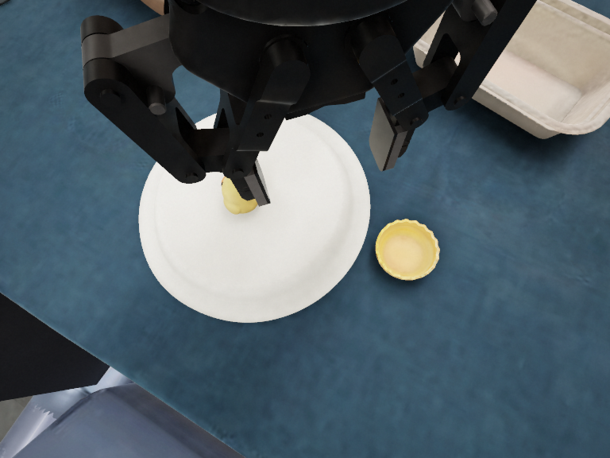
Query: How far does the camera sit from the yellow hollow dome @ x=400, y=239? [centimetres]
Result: 26.6 cm.
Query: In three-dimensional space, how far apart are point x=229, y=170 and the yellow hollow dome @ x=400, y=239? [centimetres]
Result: 17.0 cm.
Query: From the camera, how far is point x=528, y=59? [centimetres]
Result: 31.9 cm.
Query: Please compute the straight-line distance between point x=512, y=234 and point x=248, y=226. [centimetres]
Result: 21.4 cm.
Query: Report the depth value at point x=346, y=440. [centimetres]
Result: 22.7 cm.
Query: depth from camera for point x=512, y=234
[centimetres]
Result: 26.7 cm.
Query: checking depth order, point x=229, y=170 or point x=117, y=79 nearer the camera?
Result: Point x=117, y=79.
